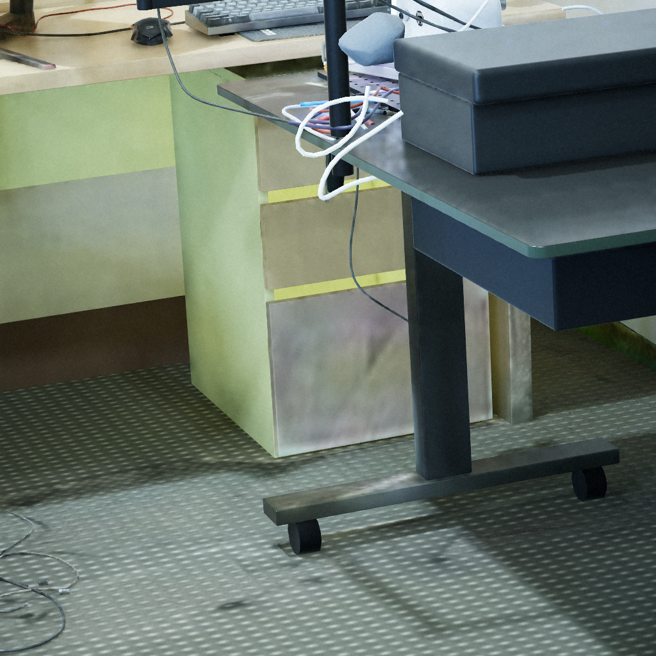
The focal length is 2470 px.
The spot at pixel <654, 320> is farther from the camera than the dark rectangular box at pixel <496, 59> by 1.62 metres.
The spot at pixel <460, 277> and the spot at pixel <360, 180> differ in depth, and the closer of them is the spot at pixel <360, 180>.
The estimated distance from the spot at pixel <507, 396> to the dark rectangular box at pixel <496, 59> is 1.46 metres.
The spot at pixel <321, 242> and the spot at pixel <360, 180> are 1.07 metres apart.
